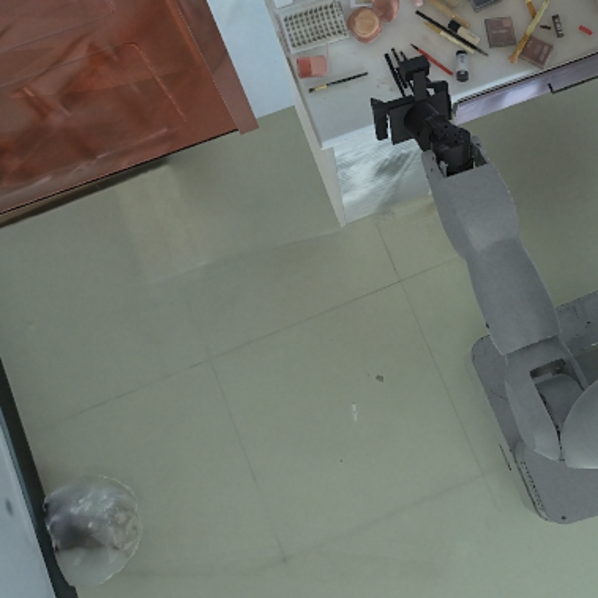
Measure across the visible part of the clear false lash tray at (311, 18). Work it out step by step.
True size ≈ 14.3 cm
Edges: (277, 24), (342, 6)
Size in pixels = √((342 - 277)² + (24 - 6)²) = 67 px
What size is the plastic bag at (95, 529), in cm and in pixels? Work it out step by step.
True size ≈ 28.1 cm
Edges: (80, 476), (109, 577)
Size in pixels = √((109 - 80)² + (577 - 476)²) = 105 px
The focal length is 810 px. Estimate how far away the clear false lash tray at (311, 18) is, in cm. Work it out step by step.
Distance = focal length × true size / size in pixels = 810 × 14.3 / 67 = 172.9 cm
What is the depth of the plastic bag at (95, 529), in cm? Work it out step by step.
Distance = focal length × true size / size in pixels = 810 × 28.1 / 105 = 216.8 cm
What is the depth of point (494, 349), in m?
2.117
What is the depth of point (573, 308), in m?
2.139
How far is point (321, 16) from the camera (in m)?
1.743
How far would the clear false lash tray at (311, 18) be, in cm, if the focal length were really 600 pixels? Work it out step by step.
Distance = focal length × true size / size in pixels = 600 × 14.3 / 67 = 128.1 cm
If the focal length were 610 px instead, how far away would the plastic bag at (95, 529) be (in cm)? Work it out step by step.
Distance = focal length × true size / size in pixels = 610 × 28.1 / 105 = 163.2 cm
